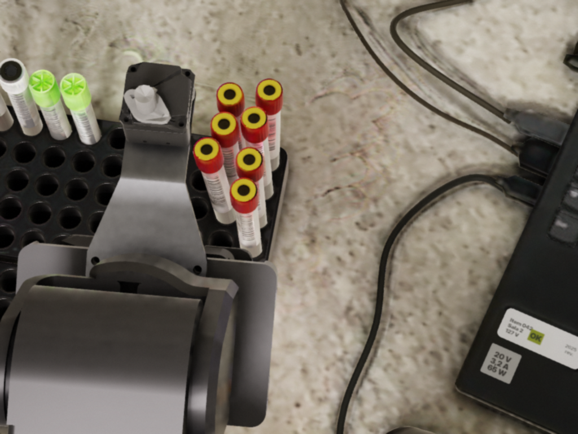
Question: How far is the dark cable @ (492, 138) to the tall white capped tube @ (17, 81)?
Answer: I'd say 28.4 cm.

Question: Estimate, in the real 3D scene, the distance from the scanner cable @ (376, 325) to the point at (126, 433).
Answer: Best guess: 40.4 cm.

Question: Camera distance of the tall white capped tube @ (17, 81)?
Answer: Roughly 83.2 cm from the viewpoint.

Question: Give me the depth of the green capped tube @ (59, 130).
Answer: Close to 90.0 cm.

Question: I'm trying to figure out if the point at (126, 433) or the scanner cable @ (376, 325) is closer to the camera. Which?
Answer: The point at (126, 433) is closest.

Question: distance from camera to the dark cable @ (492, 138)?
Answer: About 91.7 cm from the camera.

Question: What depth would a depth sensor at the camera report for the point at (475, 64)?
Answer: The depth is 94.9 cm.

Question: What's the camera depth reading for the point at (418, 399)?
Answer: The camera is 87.2 cm from the point at (418, 399).

